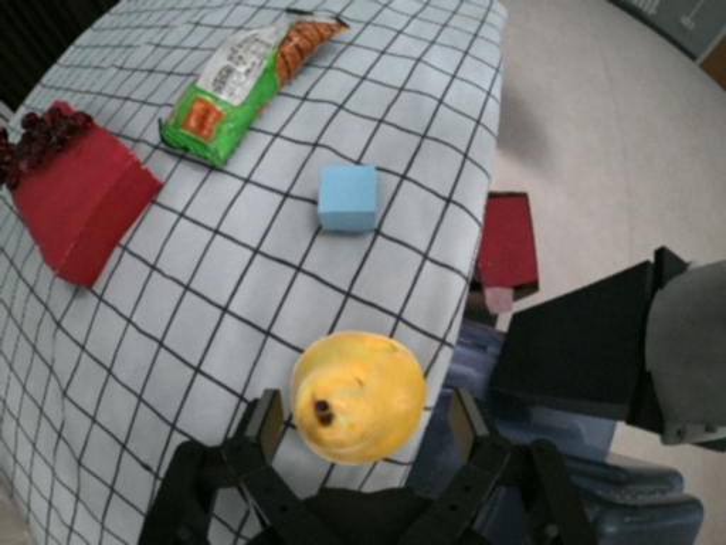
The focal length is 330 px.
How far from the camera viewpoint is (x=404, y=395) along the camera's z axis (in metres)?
0.146

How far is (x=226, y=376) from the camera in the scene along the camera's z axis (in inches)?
7.98

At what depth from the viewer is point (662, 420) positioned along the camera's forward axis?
0.581 ft

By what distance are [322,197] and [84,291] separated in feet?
0.756

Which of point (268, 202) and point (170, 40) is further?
point (170, 40)

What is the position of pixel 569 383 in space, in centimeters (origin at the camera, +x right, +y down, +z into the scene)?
(22.5, 12.1, 29.3)

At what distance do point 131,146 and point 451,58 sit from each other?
1.123ft

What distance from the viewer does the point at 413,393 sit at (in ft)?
0.498

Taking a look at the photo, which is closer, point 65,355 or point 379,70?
point 65,355

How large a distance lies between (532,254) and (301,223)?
643 mm

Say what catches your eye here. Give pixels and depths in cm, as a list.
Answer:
- yellow pear (363, 379): 13.1 cm
- light blue cube (339, 197): 19.9 cm
- snack bag (197, 125): 22.3 cm

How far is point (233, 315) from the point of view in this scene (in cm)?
21.3

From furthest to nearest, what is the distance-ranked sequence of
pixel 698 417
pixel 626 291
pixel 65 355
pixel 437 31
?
pixel 437 31 > pixel 626 291 > pixel 65 355 > pixel 698 417

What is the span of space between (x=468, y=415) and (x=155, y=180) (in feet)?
0.933

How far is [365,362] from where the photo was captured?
0.477ft

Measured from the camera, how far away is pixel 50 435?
178 millimetres

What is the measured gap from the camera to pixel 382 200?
0.229 m

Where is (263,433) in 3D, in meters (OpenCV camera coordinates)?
(-0.041, 0.066, 0.119)
